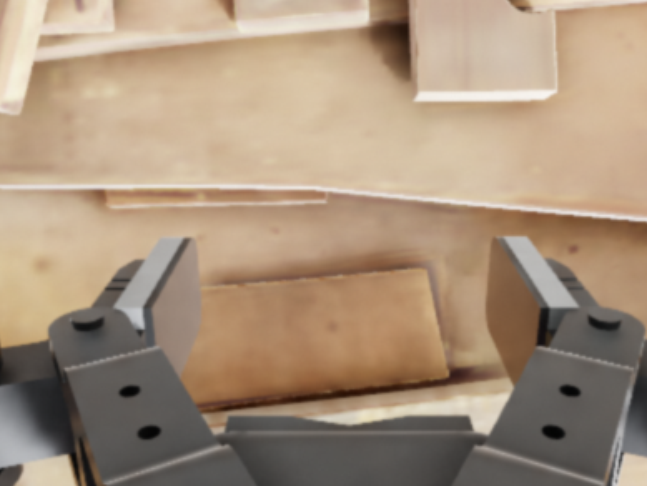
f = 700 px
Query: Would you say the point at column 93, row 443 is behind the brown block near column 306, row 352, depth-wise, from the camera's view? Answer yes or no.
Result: no
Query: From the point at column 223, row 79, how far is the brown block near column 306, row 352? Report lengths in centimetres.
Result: approx 9.7 centimetres
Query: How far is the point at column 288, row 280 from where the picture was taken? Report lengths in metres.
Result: The camera is 0.252 metres from the point at column 288, row 280.
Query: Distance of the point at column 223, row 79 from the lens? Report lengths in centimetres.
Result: I'd estimate 23.2 centimetres.
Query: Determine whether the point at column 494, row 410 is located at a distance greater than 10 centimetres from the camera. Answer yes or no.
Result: yes
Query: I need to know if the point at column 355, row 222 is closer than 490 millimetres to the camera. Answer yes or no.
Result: yes
